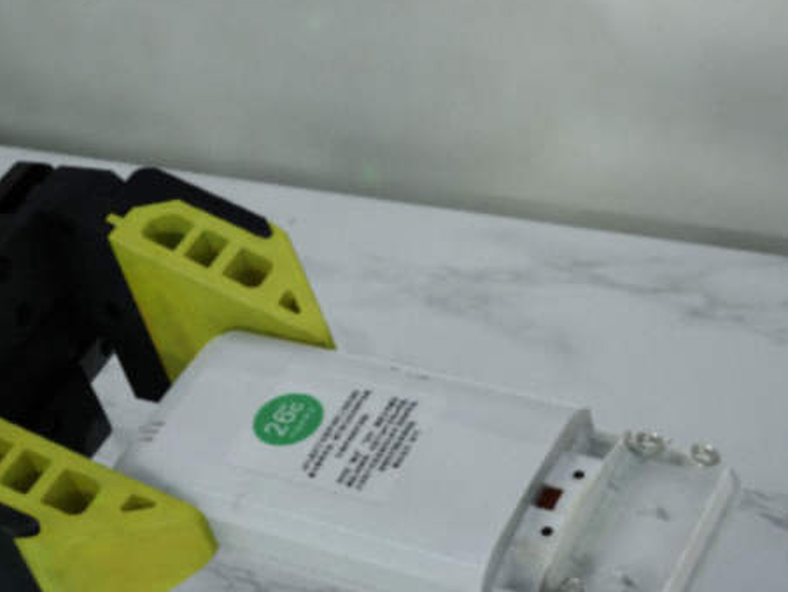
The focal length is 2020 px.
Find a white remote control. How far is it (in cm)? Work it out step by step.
Pixel: (503, 465)
Opposite edges: (142, 426), (714, 555)
Size in pixels = sqrt((714 - 142)^2 + (555 - 426)^2) = 586 px
Real size ≈ 12.8 cm
Distance from the camera = focal length * real size / size in pixels = 2020 * 12.8 / 586 = 44.1 cm
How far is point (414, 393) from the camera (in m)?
0.441
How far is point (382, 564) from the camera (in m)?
0.412
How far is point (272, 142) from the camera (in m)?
0.996
